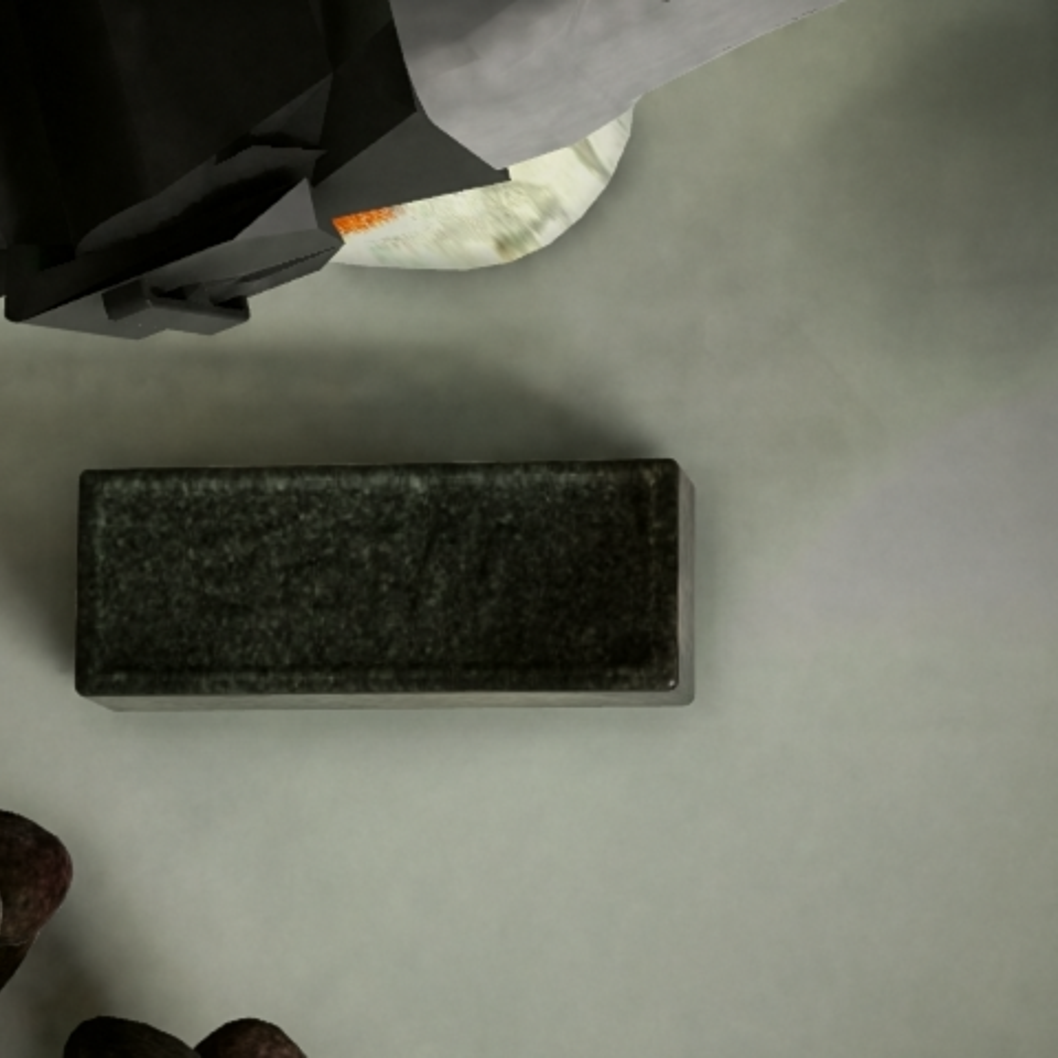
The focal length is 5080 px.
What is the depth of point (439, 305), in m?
1.075
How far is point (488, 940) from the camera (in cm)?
105.4
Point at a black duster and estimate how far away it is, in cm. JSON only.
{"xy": [437, 611], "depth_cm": 103.3}
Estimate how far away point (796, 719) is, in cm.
104.9
